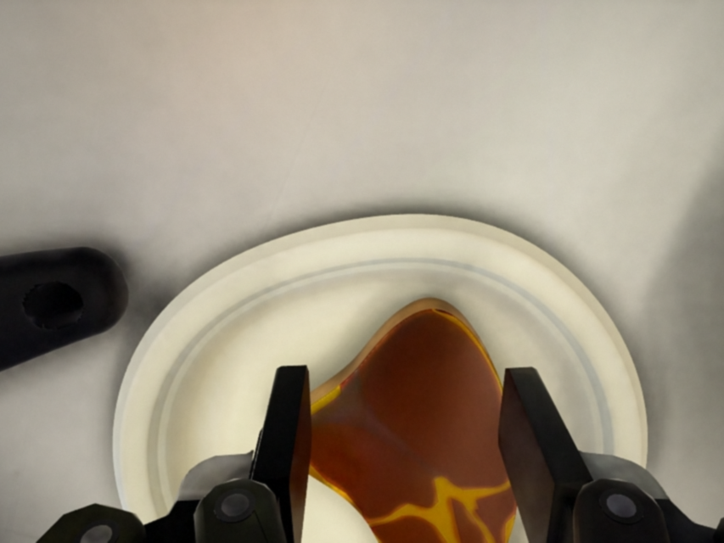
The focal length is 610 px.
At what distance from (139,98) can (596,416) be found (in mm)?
155

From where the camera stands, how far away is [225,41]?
160 millimetres

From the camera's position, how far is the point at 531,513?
0.368ft

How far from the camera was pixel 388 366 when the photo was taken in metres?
0.165

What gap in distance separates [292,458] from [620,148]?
0.123m

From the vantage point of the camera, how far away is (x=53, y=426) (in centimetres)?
18.7

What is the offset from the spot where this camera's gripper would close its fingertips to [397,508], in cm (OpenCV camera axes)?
(0.1, 4.1, 3.9)

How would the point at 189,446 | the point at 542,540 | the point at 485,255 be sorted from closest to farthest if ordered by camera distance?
the point at 542,540 → the point at 485,255 → the point at 189,446

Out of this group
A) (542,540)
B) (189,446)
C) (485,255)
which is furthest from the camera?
(189,446)

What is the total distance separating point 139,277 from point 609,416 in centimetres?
13.9

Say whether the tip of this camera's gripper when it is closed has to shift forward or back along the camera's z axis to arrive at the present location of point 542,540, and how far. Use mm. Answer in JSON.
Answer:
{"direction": "back", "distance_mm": 33}

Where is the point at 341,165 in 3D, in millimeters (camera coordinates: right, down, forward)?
(-6, -30, 168)

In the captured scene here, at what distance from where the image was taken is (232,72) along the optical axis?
0.162 m

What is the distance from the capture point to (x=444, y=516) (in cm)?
17.7

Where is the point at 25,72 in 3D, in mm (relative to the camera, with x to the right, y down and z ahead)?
(-90, -54, 162)

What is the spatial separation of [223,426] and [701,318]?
0.145 m

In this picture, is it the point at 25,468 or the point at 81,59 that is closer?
the point at 81,59

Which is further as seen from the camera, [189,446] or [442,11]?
[189,446]

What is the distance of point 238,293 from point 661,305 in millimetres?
121

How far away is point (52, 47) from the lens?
0.160 meters

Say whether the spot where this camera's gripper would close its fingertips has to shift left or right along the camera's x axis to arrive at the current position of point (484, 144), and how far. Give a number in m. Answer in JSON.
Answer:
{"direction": "right", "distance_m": 0.024}

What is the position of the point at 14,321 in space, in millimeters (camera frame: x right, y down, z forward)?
(-90, 13, 156)

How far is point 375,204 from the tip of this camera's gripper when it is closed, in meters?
0.057

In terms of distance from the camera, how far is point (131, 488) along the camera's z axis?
0.566 ft

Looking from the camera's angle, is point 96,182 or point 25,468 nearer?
point 96,182

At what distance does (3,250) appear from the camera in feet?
0.569

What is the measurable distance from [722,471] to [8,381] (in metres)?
0.222
